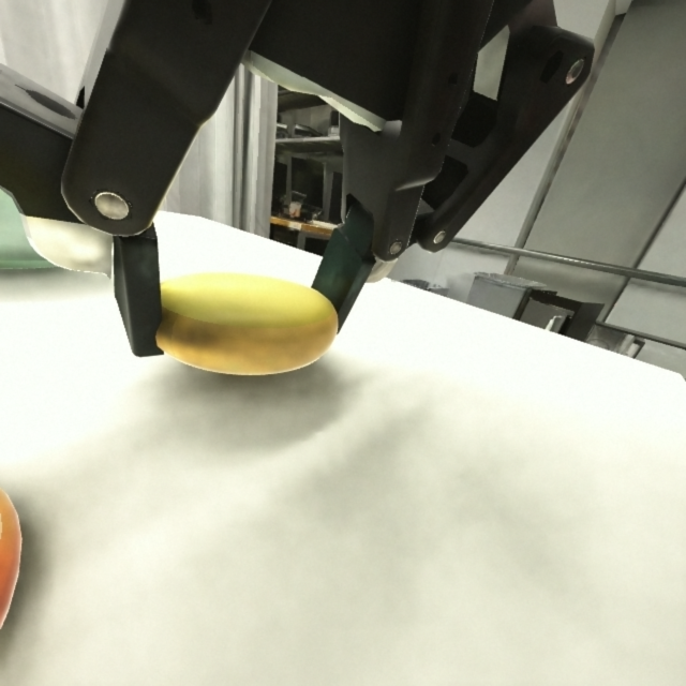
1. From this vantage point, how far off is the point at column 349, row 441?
Roughly 7.9 cm
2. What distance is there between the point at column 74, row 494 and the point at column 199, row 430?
Roughly 2.5 cm
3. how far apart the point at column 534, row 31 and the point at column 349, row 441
Roughly 11.0 cm
